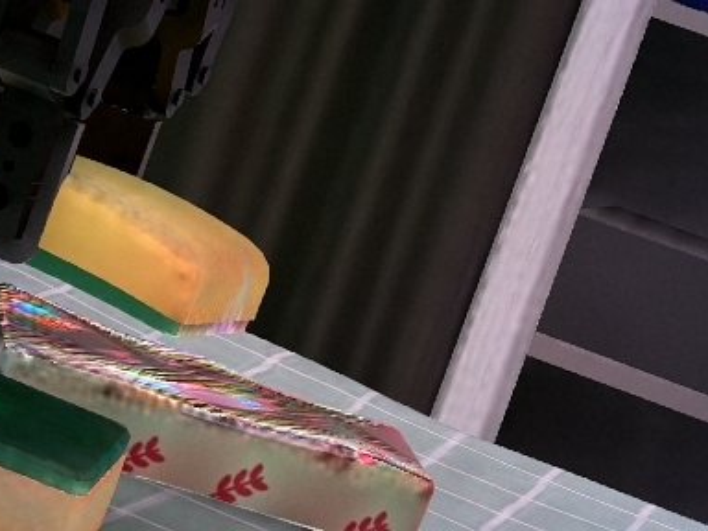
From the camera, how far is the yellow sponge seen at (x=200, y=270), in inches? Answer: 32.0 inches
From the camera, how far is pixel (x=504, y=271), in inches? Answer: 54.6 inches
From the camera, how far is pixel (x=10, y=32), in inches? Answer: 31.0 inches
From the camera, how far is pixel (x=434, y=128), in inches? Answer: 54.2 inches
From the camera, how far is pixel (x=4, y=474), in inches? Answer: 32.7 inches
